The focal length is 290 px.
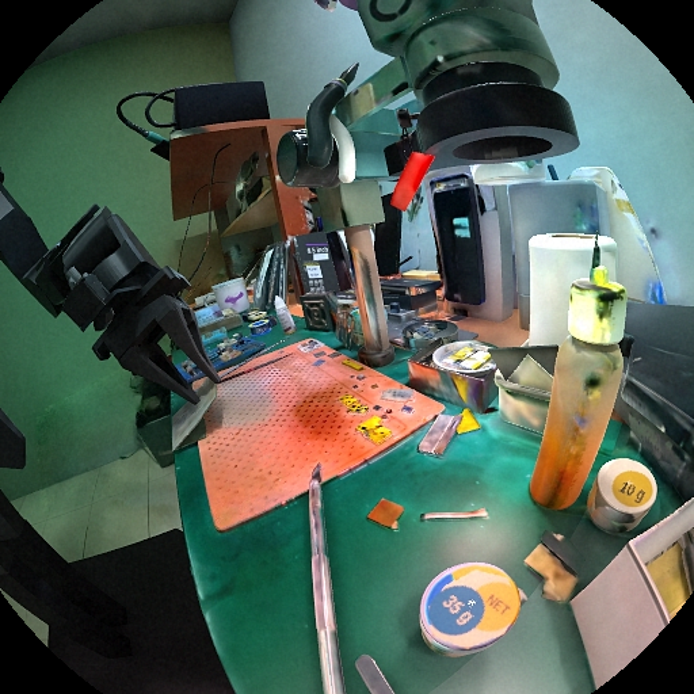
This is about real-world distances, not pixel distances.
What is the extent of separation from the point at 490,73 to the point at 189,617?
0.889 m

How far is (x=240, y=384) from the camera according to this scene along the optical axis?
311 millimetres

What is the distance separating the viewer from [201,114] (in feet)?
1.448

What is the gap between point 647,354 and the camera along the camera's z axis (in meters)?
0.125

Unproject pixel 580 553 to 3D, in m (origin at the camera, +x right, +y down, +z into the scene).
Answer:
(0.103, 0.091, 0.075)

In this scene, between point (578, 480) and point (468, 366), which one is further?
point (468, 366)

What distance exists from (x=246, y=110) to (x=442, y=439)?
741mm

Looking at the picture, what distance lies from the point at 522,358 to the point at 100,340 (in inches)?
12.14

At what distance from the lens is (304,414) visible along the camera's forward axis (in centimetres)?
23.4

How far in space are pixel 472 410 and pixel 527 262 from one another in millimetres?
196

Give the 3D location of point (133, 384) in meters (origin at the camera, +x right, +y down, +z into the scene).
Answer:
(-1.194, 0.208, 1.325)

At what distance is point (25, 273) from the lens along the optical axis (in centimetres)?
28.0

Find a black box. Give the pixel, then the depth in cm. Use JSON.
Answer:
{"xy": [237, 95], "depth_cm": 46.6}

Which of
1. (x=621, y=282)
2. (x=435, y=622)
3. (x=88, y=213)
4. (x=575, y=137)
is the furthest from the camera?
(x=621, y=282)

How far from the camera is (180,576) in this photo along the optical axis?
1.592 feet

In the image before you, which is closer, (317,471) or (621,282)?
(317,471)

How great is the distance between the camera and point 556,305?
137 millimetres

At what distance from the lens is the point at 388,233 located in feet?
1.707

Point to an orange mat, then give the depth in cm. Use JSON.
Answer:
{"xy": [281, 422], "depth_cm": 22.8}
